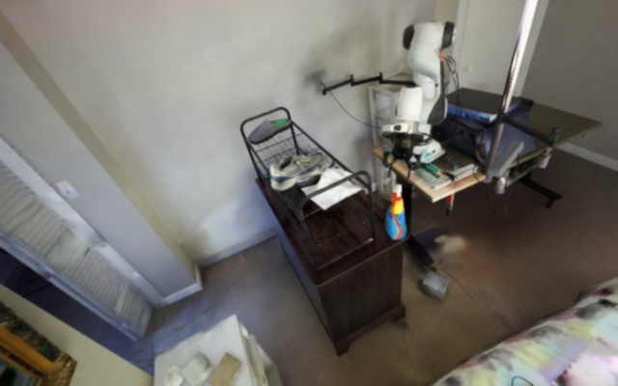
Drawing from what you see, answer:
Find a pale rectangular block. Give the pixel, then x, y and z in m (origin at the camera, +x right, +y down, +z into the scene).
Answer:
(200, 372), at (-0.402, 0.666, 1.019)

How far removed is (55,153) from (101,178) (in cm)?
21.3

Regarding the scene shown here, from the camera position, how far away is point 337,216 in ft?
4.59

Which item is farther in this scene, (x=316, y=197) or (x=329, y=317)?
(x=329, y=317)

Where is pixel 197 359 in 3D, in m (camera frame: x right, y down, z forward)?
(-0.428, 0.640, 1.057)

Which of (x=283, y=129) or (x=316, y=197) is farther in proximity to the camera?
(x=283, y=129)

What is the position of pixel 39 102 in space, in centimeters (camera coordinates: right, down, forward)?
(-118.4, -39.6, 120.8)

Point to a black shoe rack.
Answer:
(349, 178)

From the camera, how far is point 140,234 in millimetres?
1736

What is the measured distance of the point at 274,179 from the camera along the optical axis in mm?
1094

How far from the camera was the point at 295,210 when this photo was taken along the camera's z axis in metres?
1.01

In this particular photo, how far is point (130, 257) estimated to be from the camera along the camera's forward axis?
5.887 ft

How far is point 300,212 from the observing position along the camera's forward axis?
3.079ft

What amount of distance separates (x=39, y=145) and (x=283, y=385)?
1.74 m

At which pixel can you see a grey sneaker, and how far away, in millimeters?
[294,164], 1093 millimeters

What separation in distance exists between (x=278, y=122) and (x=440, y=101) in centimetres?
82.1

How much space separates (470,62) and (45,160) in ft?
9.66

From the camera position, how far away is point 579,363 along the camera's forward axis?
101.2 centimetres

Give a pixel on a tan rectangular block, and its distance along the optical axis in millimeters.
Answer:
(231,370), 1030 millimeters

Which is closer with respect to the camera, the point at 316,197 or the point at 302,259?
the point at 316,197

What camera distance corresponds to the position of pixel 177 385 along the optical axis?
40.17 inches

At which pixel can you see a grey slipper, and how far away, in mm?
(262, 136), 1458 mm
